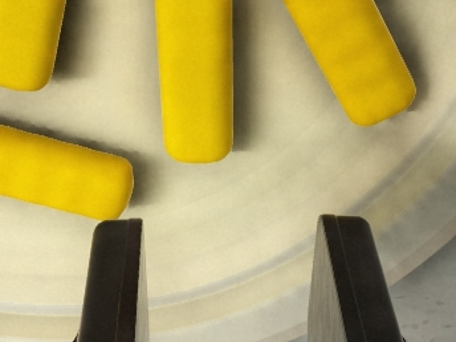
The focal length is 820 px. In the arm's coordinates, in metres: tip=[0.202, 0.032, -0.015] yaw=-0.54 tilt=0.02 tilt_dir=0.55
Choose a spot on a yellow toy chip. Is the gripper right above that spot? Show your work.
Yellow toy chip: at (340, 40)
Where the gripper would land: (222, 133)
Gap right in the image ≈ 0.019 m
Gap up in the image ≈ 0.017 m
Image right, in the arm's axes = (cos(yaw), sin(yaw)) = (cos(-0.54), sin(-0.54)) = (0.858, -0.514)
Image up, in the arm's axes = (-sin(yaw), cos(yaw)) = (0.514, 0.858)
Move = gap right × image right + gap up × image up = 0.019 × (0.858, -0.514) + 0.017 × (0.514, 0.858) = (0.025, 0.005) m
Goal = tip + move = (0.202, 0.032) + (0.025, 0.005) = (0.227, 0.037) m
Length of the move = √(0.025² + 0.005²) = 0.025 m
Lined up (within 0.02 m)? 0.025 ≥ 0.02, so no
